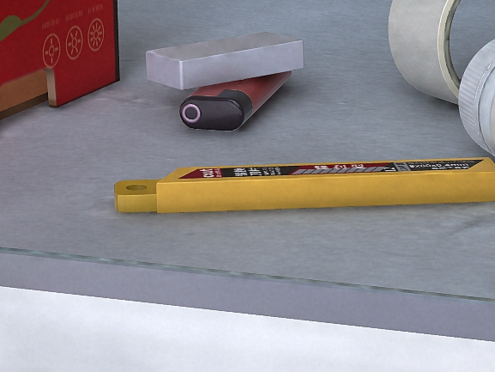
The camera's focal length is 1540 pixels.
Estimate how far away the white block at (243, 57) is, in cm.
53.3
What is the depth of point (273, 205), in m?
0.423
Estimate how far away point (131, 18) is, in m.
0.712
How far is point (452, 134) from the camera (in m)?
0.502
